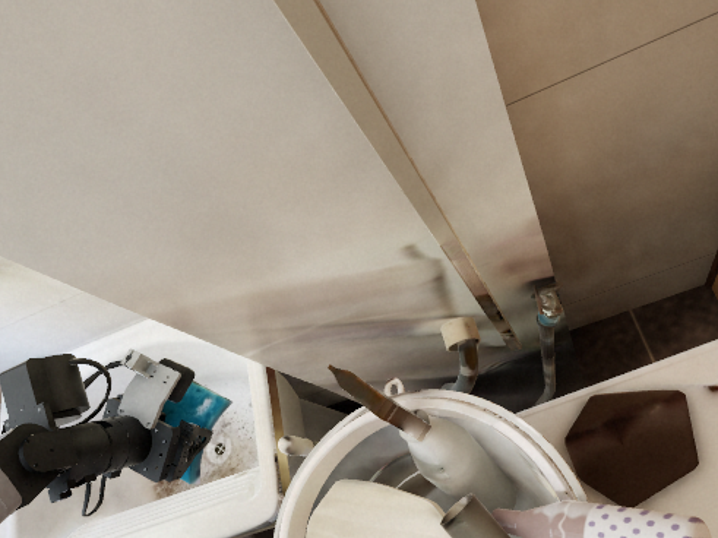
In this image, the depth of the spotted bottle seen at 579,531 is roughly 18.2 inches.
In this image, the depth of the beige pipe socket seen at 456,335 is roughly 31.2 inches.
In this image, the depth of the dark brown slab seen at 620,452 is roughly 27.3 inches.
